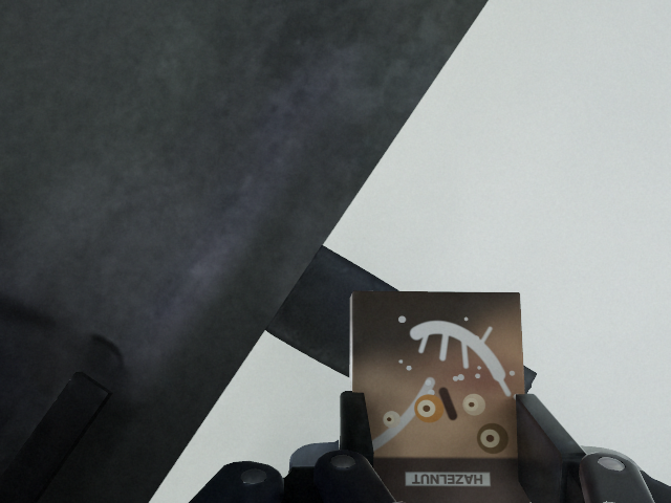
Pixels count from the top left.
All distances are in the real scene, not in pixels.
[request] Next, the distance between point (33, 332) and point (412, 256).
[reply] 94.8 cm
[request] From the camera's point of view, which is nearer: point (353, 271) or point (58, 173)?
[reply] Point (353, 271)
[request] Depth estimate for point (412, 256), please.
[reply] 26.2 cm
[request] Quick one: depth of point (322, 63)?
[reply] 112.6 cm
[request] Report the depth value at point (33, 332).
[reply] 101.1 cm
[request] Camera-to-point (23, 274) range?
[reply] 103.0 cm
